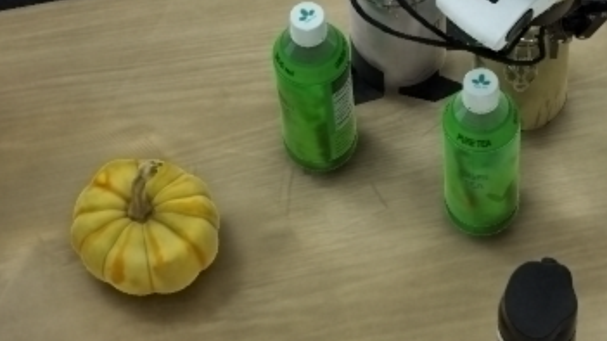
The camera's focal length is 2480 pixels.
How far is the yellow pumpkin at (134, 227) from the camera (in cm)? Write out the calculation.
Actual size ≈ 12.8 cm
Edges: (70, 227), (219, 227)
Size in the image = 219 - 70 = 149 px
Depth = focal length * actual size / size in the image = 2480 * 12.8 / 149 = 213.0 cm
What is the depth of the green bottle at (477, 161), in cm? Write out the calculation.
Actual size ≈ 6.4 cm
Edges: (444, 161), (518, 161)
Size in the image = 518 - 444 = 74 px
Depth = focal length * actual size / size in the image = 2480 * 6.4 / 74 = 214.5 cm
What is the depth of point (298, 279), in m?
2.202
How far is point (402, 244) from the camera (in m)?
2.221
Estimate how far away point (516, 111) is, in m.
2.109
